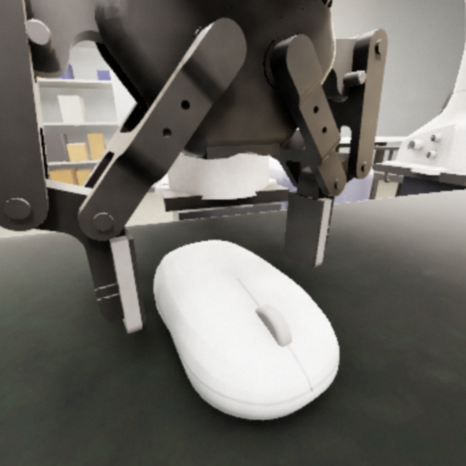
### If you measured the white mouse located at (209,296) with a tape, what would you get along its longest side, in cm? Use a full sentence.
In the real world, the longest dimension of the white mouse located at (209,296) is about 9 centimeters.

### What would you say the width of the white mouse located at (209,296) is, in cm? Use a full sentence.
To grasp the white mouse located at (209,296), the gripper must open about 6 centimeters.

